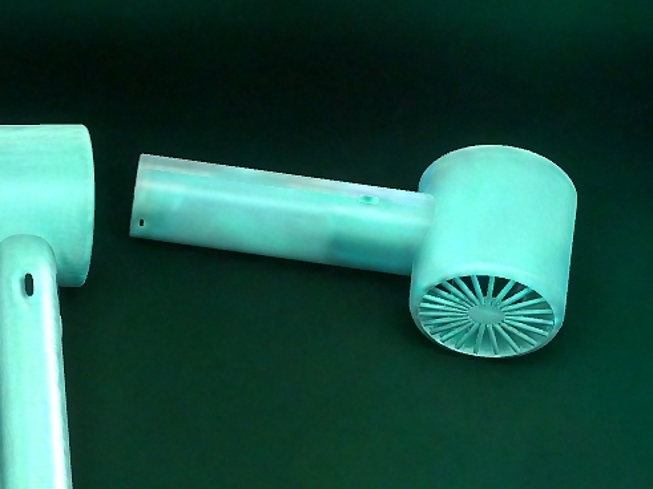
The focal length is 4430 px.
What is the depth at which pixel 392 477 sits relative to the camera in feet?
4.844

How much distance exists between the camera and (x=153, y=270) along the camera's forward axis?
150.9 centimetres

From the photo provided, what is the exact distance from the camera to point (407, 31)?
159.7cm

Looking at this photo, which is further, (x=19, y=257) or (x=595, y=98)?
(x=595, y=98)

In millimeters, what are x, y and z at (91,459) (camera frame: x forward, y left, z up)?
(1457, 78, -71)

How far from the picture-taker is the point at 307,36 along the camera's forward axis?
5.204ft

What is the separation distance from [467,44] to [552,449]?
0.579ft

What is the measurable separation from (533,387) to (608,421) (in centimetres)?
2.8

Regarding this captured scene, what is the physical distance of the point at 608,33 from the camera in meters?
1.615

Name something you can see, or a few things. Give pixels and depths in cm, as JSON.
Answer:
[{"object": "handheld fan", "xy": [9, 176], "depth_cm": 145.4}]

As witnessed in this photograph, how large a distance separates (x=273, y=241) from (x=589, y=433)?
12.6 cm

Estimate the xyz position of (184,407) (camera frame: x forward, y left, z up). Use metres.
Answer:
(1.477, 0.047, -0.054)

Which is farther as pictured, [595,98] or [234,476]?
[595,98]

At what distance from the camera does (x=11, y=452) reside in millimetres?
1414

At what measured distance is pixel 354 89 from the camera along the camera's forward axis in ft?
5.169

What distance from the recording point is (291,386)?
1.491 m

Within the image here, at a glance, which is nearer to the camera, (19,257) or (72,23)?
(19,257)

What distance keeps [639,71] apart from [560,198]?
121mm
